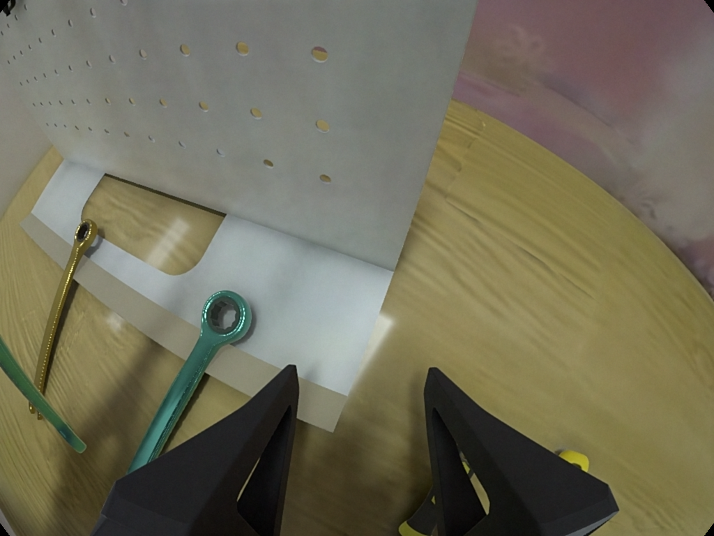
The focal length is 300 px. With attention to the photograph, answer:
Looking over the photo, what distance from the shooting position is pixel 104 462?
0.113 metres

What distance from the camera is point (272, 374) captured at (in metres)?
0.137

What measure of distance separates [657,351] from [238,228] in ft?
1.008

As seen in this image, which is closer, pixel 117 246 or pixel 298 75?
pixel 298 75

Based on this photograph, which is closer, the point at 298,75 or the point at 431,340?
the point at 298,75

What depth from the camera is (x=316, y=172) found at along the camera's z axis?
110 mm

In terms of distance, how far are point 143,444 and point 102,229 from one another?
0.156m

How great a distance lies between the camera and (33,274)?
0.155m

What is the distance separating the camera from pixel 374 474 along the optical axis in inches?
4.83

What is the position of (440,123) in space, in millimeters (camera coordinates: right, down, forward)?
(23, -39, 74)

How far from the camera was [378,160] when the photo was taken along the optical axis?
0.094 m

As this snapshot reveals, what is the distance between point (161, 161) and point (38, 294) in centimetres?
17.2

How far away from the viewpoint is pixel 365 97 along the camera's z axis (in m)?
0.075

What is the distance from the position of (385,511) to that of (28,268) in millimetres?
338

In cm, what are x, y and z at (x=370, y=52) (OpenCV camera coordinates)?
(0.3, -5.3, 6.2)

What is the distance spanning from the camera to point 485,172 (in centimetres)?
18.7

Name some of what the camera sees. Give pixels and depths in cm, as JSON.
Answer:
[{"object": "gold wrench", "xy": [79, 243], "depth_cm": 14.9}]

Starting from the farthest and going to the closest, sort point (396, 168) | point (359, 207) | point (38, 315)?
point (38, 315)
point (359, 207)
point (396, 168)
